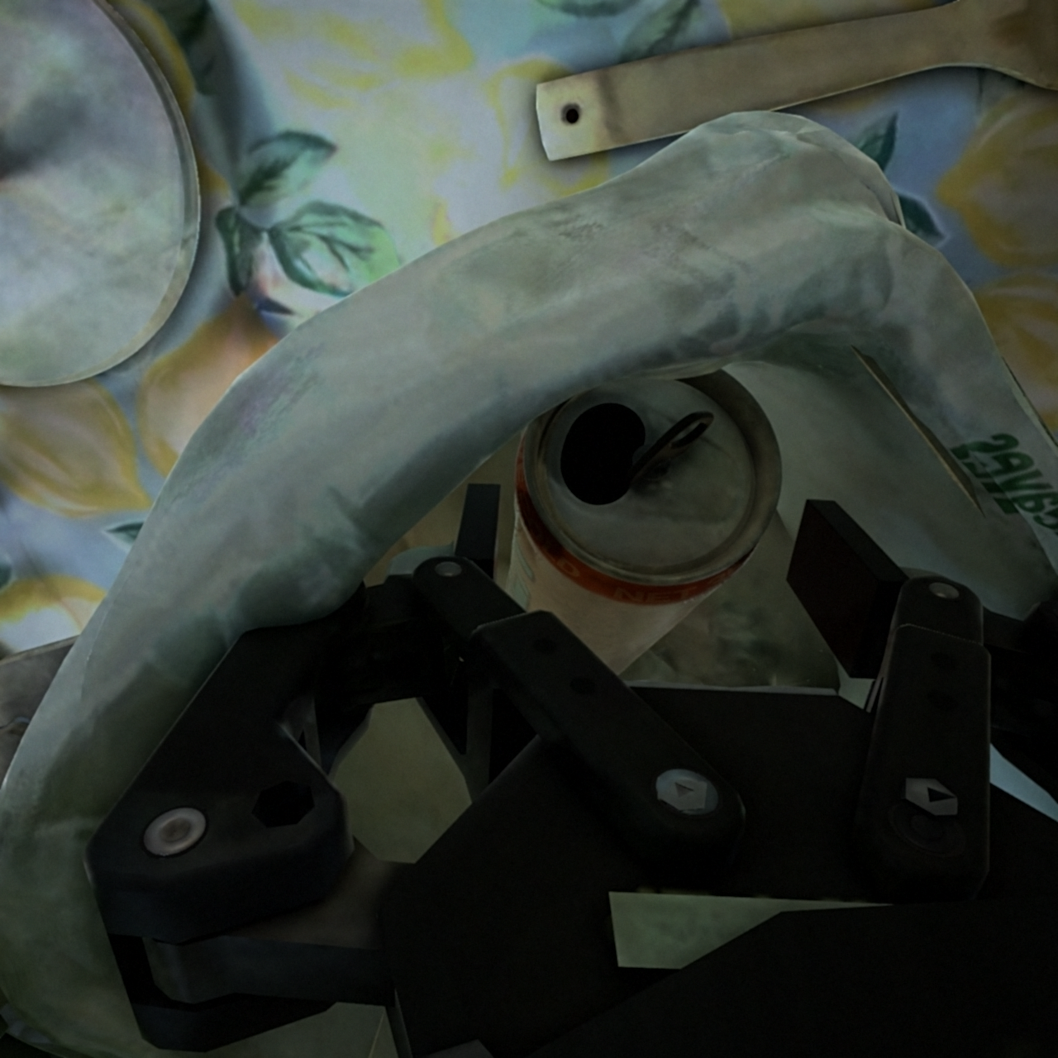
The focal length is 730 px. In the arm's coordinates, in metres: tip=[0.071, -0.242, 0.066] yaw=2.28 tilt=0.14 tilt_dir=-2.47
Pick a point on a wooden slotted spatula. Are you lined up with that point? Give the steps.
Wooden slotted spatula: pixel (783, 59)
Spot straight below the gripper: (615, 464)
Error right in the image ~ 0.063 m
Error up in the image ~ 0.135 m
Image right, in the arm's axes = (cos(yaw), sin(yaw)) = (cos(2.28), sin(2.28)) = (-0.651, 0.759)
Image up, in the arm's axes = (-sin(yaw), cos(yaw)) = (-0.759, -0.651)
Move = error right * image right + error up * image up = 0.063 * (-0.651, 0.759) + 0.135 * (-0.759, -0.651) = (-0.143, -0.040) m
Goal = tip + move = (0.071, -0.242) + (-0.143, -0.040) = (-0.072, -0.282) m
Length of the move = sqrt((-0.143)**2 + (-0.040)**2) = 0.148 m
Lined up (within 0.02 m)? 0.148 >= 0.02, so no
